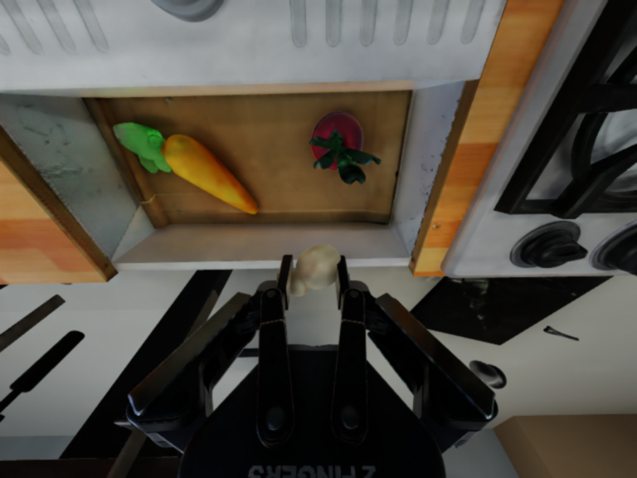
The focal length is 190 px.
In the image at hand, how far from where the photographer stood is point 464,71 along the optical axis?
114 millimetres

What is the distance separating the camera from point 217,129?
0.213 m

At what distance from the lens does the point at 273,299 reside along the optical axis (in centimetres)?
10.8

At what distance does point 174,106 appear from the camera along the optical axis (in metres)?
0.205

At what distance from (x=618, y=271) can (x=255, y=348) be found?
1.500 meters

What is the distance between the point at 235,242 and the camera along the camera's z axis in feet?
0.787

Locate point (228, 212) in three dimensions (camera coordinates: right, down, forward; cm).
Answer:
(-12.4, -3.6, 26.7)

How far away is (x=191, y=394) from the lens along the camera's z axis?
0.237 feet

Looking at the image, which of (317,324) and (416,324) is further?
(317,324)

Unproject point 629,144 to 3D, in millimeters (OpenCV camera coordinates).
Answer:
(188, -57, 117)

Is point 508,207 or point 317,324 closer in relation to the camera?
point 508,207

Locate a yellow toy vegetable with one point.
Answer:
(189, 160)

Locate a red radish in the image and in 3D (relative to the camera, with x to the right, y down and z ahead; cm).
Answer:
(326, 142), at (0.5, -6.4, 12.8)

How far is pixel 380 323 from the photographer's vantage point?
10.9 cm

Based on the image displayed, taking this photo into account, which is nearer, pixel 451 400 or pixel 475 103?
pixel 451 400

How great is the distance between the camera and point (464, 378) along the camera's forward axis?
76 millimetres

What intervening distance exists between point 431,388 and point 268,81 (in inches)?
6.80

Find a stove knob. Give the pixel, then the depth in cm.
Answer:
(551, 251), 15.3 cm

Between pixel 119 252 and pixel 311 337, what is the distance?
1.234m

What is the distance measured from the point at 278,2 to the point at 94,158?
0.233m
